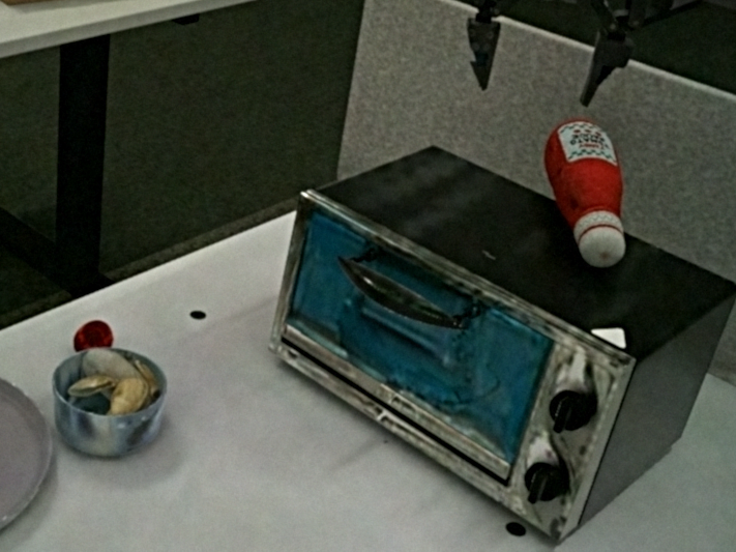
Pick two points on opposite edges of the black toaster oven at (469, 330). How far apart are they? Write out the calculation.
Actual span ≈ 43.7 cm
Edge pixels: (288, 248), (684, 428)
Apparent span = √((684 − 288)² + (428 − 248)²) = 435 px
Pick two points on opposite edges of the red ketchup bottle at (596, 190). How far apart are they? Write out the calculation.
Actual span ≈ 6.8 cm
Edge pixels: (557, 204), (622, 182)
Apparent span = √((622 − 557)² + (204 − 182)²) = 69 px
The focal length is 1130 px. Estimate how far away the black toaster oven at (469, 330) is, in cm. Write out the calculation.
Depth = focal length × actual span ÷ apparent span = 1130 × 43.7 ÷ 435 = 113.5 cm
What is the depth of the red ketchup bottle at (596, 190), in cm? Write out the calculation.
Depth = focal length × actual span ÷ apparent span = 1130 × 6.8 ÷ 69 = 111.4 cm
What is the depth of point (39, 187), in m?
2.804
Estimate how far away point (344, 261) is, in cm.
109.1
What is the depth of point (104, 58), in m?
2.166
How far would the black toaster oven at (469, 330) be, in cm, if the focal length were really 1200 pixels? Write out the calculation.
Depth = focal length × actual span ÷ apparent span = 1200 × 43.7 ÷ 435 = 120.6 cm
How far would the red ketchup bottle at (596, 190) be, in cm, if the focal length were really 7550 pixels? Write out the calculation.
Depth = focal length × actual span ÷ apparent span = 7550 × 6.8 ÷ 69 = 744.1 cm
